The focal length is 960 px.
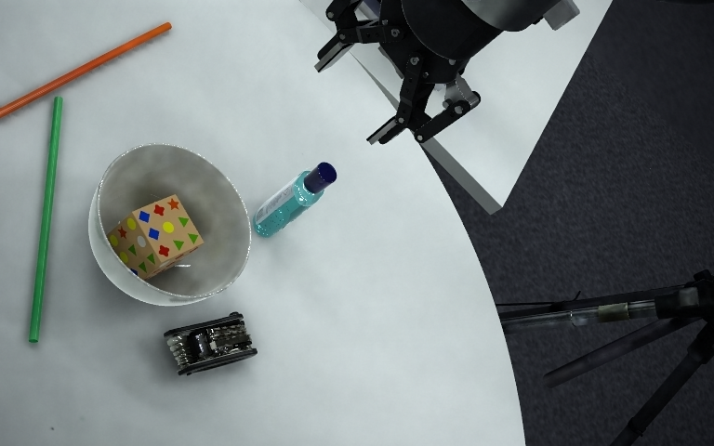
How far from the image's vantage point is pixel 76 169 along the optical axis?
91.6 cm

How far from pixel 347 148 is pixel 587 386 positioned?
1448 millimetres

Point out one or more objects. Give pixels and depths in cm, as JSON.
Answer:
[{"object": "green straw", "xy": [38, 310], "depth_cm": 82.5}, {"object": "teal sanitizer bottle", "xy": [295, 190], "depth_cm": 95.4}, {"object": "orange straw", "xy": [50, 85], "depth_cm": 92.9}, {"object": "puzzle cube", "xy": [147, 246], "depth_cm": 85.7}]

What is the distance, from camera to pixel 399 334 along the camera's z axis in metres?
1.072

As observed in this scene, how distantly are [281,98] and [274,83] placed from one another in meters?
0.020

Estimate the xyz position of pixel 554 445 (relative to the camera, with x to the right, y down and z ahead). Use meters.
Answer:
(0.458, 0.516, 2.221)

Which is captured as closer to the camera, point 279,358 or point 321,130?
point 279,358

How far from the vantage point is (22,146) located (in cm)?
89.2

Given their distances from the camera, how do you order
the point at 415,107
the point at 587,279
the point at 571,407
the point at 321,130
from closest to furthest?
the point at 415,107 < the point at 321,130 < the point at 571,407 < the point at 587,279

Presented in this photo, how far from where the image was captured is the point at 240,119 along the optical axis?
1066 mm

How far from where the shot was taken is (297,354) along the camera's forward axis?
97.8cm

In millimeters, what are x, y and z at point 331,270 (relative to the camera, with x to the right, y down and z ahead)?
(-28, 53, 1052)

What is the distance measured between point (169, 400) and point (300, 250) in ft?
0.782

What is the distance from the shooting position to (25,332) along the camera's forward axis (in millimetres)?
819

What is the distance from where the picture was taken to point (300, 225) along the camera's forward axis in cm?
105.3

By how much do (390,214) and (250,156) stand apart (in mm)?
193

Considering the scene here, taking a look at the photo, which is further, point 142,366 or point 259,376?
point 259,376

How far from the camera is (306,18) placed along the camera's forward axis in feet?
3.947
